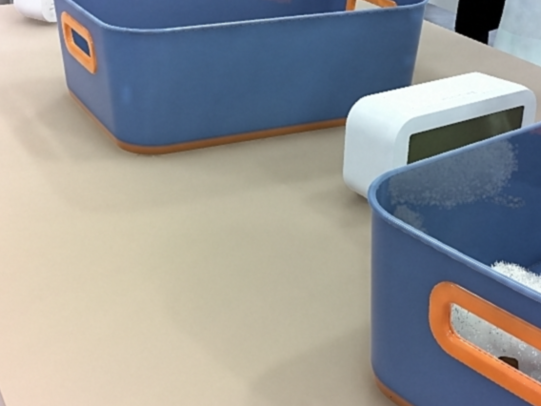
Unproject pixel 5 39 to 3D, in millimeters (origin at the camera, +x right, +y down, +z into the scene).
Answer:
(-275, -170, 945)

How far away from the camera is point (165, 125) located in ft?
2.175

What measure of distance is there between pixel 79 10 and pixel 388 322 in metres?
0.389

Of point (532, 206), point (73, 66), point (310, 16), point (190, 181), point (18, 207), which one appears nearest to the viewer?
point (532, 206)

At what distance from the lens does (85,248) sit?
21.31 inches

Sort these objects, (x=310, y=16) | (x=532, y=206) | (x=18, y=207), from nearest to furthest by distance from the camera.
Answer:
1. (x=532, y=206)
2. (x=18, y=207)
3. (x=310, y=16)

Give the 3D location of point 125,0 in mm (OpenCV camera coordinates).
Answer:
(-129, -180, 810)

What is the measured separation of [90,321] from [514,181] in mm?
233

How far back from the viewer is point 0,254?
531 millimetres

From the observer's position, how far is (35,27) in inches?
39.11

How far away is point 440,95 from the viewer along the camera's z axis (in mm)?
598

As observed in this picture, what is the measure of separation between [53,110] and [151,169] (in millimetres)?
152

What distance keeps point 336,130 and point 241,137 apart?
0.083 metres

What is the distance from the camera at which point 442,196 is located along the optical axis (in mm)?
442

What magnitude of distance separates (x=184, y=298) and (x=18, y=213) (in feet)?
0.492

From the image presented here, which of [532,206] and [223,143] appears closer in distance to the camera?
[532,206]

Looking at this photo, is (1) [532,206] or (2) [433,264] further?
(1) [532,206]

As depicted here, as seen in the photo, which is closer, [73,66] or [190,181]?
[190,181]

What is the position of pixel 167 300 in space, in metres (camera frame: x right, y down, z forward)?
(-0.056, 0.053, 0.491)

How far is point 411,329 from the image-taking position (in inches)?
15.15

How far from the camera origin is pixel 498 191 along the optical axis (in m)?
0.471

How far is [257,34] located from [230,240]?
183mm

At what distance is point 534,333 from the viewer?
325 millimetres
